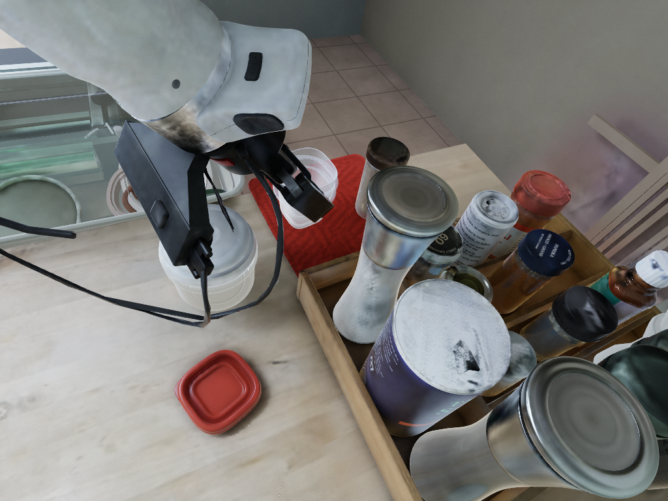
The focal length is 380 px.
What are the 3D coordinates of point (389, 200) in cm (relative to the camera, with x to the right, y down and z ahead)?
(3.8, -3.4, 25.8)

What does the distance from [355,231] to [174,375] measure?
0.268m

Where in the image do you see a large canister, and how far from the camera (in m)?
[420, 403], 0.270 m

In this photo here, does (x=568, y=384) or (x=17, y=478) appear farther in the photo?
(x=17, y=478)

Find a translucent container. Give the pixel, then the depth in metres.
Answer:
[228, 295], 0.382 metres

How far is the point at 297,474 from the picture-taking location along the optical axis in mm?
330

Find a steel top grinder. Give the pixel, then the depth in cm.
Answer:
(619, 454), 17.8 cm

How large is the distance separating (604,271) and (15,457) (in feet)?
2.041

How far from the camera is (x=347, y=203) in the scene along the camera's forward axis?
52.5 centimetres

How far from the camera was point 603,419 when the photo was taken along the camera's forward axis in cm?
18.7

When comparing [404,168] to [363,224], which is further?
[363,224]

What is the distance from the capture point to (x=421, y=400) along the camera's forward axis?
0.266 meters

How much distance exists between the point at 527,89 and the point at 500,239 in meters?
1.671

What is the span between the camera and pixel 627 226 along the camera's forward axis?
1.386 m

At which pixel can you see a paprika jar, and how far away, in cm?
(521,279), 38.8 cm

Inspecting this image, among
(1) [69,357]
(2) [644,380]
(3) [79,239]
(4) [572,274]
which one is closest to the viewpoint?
(2) [644,380]

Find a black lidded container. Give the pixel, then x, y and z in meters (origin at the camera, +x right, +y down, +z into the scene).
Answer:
(575, 313), at (0.221, 0.058, 0.345)

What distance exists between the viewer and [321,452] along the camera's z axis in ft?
1.124

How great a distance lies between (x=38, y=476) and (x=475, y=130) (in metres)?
2.202

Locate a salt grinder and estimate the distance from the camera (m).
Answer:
[416, 207], 0.258 m

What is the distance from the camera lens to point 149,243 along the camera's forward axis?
17.58 inches

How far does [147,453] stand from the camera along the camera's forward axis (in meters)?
0.324

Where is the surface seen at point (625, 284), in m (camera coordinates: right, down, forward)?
(0.272, 0.032, 0.352)
